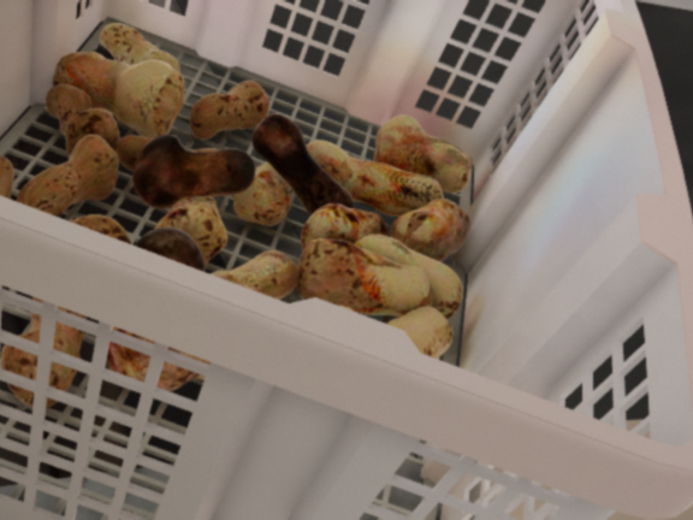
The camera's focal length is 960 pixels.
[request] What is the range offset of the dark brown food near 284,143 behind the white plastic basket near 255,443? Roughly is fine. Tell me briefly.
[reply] 23 centimeters more distance.
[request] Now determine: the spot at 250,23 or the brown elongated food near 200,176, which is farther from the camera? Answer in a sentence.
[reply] The spot at 250,23 lies farther out.
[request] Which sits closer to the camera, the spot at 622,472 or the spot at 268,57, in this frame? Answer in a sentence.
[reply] The nearer one is the spot at 622,472.
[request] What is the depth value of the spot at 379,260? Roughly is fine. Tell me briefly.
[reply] Roughly 49 centimeters from the viewpoint.
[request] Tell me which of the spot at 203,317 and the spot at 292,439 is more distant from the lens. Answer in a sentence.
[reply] The spot at 292,439 sits farther back.
